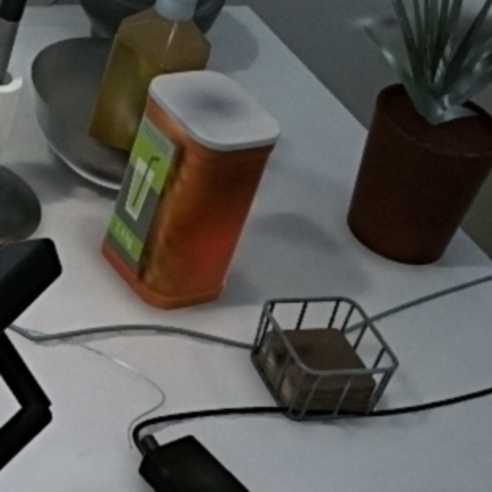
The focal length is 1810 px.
* **the orange canister width:** 0.14 m
* **real length of the orange canister:** 0.26 m
